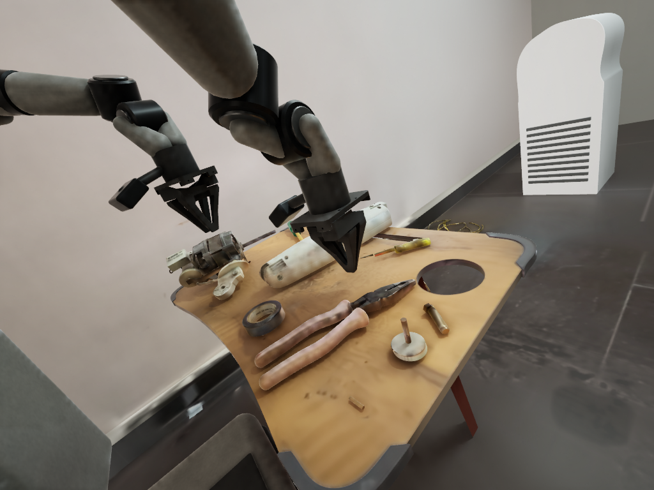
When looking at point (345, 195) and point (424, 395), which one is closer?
point (424, 395)

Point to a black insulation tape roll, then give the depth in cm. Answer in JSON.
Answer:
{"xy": [251, 325], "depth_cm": 35.8}

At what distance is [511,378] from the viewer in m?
0.713

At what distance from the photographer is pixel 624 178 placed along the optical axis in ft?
4.789

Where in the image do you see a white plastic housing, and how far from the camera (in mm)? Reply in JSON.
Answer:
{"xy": [286, 264], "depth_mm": 449}

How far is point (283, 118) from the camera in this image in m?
0.263

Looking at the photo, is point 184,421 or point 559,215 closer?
point 184,421

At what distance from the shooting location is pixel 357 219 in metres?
0.344

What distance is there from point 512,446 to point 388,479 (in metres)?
0.613

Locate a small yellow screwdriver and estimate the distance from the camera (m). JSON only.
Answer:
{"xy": [422, 243], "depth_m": 0.431}

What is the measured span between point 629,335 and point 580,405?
0.280 metres

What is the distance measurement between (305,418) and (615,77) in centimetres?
204.3

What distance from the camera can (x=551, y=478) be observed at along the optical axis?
1.713ft

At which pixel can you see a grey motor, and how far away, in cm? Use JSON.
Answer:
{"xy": [219, 259], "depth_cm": 55.5}

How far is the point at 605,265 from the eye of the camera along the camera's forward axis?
95.8 centimetres

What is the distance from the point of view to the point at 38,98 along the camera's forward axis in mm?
412

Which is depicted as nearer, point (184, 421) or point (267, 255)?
point (267, 255)

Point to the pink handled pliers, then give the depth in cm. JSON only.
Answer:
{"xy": [324, 344], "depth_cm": 28.6}

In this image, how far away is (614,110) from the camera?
1.380 m

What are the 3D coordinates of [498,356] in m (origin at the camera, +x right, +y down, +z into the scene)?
(0.496, 0.324, 0.779)

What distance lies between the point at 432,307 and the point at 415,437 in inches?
5.17

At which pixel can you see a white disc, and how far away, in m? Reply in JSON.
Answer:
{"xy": [406, 343], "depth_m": 0.259}

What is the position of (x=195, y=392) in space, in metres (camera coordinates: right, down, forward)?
(-0.465, 0.521, 0.953)
